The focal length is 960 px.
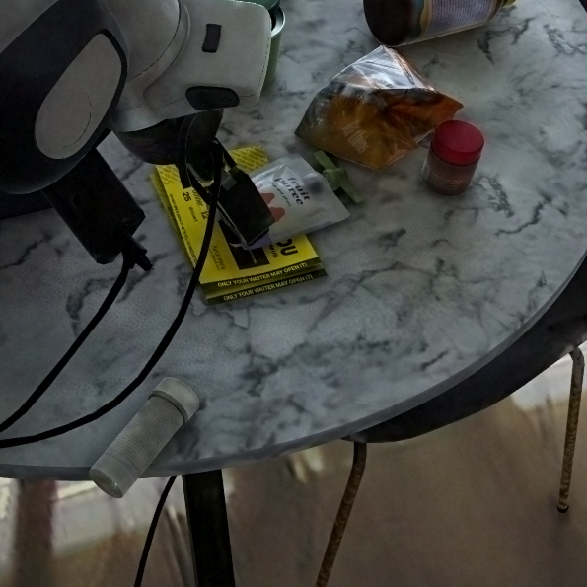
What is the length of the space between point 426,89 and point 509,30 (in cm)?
26.6

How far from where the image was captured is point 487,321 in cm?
77.7

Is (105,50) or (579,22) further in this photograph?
(579,22)

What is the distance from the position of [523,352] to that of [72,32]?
2.598 ft

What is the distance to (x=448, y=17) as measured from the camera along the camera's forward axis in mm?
966

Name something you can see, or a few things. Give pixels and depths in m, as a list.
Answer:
- yellow black paper (281, 281): 0.775 m
- red lidded jar (438, 180): 0.850 m
- orange packet (392, 103): 0.841 m
- white tube (125, 459): 0.628 m

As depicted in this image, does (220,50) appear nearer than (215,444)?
Yes

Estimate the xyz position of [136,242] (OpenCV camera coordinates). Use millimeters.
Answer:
(-95, -31, 575)

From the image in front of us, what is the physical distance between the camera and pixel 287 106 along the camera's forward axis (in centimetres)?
91.7

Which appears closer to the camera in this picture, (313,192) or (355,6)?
(313,192)

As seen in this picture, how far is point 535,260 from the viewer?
82.6cm

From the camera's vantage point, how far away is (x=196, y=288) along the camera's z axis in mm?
762

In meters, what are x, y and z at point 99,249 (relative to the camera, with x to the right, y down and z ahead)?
(-0.117, -0.027, 0.576)

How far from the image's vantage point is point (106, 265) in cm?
76.5

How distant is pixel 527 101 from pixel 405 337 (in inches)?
13.52

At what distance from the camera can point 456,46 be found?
1010 mm

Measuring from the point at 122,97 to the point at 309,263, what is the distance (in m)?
0.261

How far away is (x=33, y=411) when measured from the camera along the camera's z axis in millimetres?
674
